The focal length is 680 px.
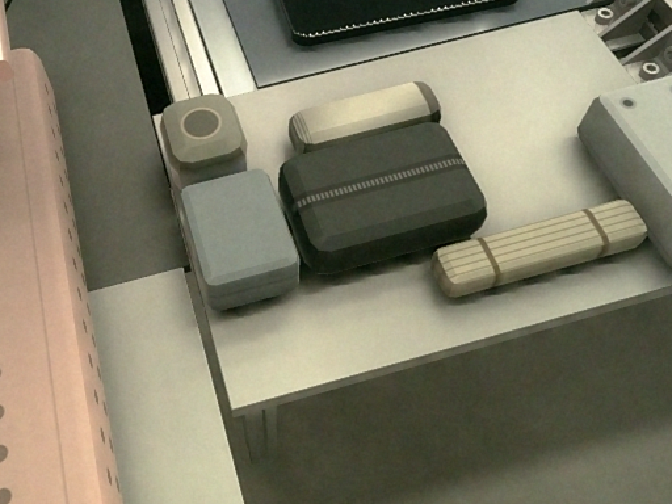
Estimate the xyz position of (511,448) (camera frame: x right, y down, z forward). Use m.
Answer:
(0.253, 0.291, 1.090)

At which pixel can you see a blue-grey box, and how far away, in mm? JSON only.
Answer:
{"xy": [239, 227], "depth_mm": 328}

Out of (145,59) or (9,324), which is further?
(145,59)

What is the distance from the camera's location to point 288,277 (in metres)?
0.328

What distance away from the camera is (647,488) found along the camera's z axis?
1.080m

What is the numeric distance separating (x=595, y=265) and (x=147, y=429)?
0.771ft

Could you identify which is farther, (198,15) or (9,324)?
(198,15)

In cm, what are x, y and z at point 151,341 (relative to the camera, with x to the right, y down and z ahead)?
(-9.2, 4.5, 33.0)

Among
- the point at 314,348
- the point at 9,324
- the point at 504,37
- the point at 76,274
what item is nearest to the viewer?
the point at 9,324

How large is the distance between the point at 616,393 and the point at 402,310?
90.7 cm

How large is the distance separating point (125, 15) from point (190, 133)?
261 mm

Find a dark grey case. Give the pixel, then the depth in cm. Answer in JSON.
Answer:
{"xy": [355, 201], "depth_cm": 34.2}

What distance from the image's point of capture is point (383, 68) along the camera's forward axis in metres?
0.428

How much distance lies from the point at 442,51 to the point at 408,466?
768 mm

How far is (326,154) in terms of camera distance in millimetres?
356

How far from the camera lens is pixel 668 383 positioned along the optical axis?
116.1 centimetres

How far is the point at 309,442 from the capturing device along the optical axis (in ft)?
3.498

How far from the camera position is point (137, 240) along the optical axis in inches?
14.04

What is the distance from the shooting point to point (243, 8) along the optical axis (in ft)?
1.471
